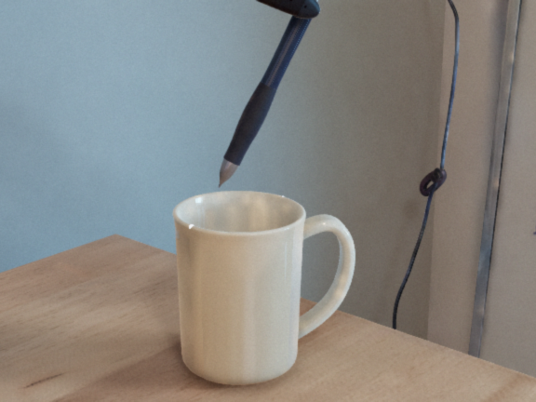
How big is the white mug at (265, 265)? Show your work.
Actual span ~ 11.6 cm
Opposite edges: (261, 191), (273, 378)
Apparent span = sqrt((273 - 261)**2 + (378 - 191)**2) = 187 px
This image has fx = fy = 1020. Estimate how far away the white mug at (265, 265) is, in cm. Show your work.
Distance = focal length * actual span / apparent span = 1020 * 11.6 / 187 = 63.3 cm
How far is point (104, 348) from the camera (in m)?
0.650
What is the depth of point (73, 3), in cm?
91.4
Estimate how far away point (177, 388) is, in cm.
60.1
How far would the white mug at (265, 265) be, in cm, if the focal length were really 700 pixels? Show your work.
Distance = focal length * actual span / apparent span = 700 * 11.6 / 187 = 43.4 cm
